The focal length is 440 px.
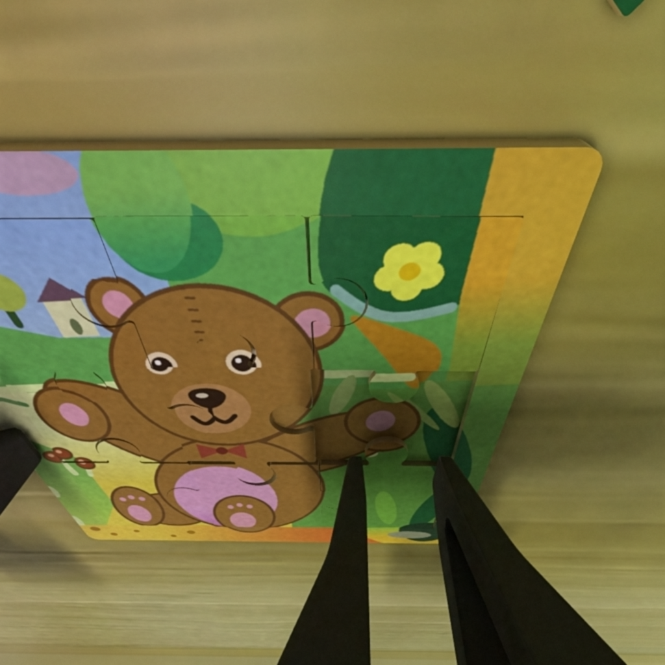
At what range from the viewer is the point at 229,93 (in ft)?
0.248

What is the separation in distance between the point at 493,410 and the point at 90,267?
105mm

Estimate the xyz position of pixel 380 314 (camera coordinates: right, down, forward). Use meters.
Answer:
(0.011, -0.004, 0.098)

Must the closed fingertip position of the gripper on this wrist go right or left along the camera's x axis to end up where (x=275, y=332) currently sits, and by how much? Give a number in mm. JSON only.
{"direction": "left", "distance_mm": 32}

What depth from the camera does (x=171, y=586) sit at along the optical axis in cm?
21.9

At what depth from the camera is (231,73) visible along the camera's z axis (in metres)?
0.074

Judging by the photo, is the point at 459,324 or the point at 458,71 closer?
the point at 458,71

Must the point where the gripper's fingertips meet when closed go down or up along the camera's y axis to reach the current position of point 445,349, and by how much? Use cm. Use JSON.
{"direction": "up", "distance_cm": 3.4}

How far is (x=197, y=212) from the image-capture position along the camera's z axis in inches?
3.29

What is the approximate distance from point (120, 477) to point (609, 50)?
165 mm

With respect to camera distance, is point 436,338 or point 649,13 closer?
point 649,13

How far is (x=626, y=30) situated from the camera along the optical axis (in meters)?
0.069

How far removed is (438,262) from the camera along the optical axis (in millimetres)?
89

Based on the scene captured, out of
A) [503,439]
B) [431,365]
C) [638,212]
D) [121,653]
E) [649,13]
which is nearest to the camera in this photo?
[649,13]

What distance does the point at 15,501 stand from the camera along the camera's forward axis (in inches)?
6.56

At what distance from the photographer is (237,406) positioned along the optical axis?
120mm

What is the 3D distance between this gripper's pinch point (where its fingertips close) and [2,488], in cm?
11.4

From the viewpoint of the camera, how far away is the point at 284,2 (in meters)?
0.067

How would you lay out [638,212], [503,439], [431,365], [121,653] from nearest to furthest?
[638,212]
[431,365]
[503,439]
[121,653]

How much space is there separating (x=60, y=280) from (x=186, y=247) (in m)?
0.030

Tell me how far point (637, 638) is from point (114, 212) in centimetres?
34.8

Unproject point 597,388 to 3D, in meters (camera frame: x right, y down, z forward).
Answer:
(0.074, 0.015, 0.121)

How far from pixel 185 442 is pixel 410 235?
0.091 meters

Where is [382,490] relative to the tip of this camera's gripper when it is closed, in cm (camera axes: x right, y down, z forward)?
(-0.2, 1.5, 2.4)

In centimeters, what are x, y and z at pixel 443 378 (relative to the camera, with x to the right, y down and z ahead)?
(2.9, 1.2, 11.4)

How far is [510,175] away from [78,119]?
0.078m

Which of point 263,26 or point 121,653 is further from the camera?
point 121,653
